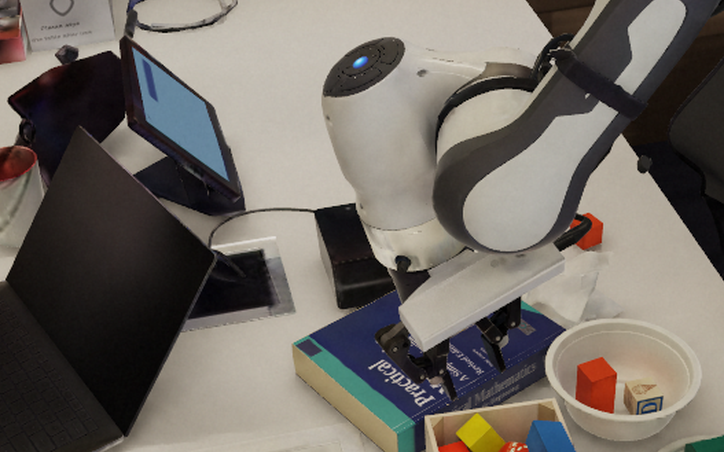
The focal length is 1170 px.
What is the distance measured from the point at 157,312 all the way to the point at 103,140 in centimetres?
59.5

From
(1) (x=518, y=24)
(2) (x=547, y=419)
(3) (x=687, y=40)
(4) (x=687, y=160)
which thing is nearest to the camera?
(3) (x=687, y=40)

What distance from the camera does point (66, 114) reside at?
1.637 metres

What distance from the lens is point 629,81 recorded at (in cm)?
75.9

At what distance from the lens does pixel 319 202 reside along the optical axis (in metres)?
1.579

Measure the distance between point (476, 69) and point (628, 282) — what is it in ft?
1.993

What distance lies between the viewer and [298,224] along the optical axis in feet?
5.050

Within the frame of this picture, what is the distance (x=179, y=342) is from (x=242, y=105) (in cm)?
56.0

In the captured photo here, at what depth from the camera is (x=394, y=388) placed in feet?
3.956

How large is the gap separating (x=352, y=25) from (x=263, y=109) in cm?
30.9

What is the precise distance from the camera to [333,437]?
1.215m

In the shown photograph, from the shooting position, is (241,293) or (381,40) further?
(241,293)

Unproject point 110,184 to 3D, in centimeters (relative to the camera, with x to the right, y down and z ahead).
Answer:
(-28.7, -4.7, 133.7)

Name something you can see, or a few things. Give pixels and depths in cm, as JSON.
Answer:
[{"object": "yellow block", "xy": [478, 437], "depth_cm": 112.2}, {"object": "black laptop", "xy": [116, 300], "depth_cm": 128.0}, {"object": "tablet", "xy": [191, 128], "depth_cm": 154.4}]

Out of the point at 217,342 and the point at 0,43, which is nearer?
the point at 217,342

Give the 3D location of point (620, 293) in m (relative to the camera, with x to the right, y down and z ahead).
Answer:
(0.304, 0.079, 1.383)

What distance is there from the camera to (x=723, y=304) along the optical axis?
1356mm

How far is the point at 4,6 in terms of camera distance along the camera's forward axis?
2.095 m
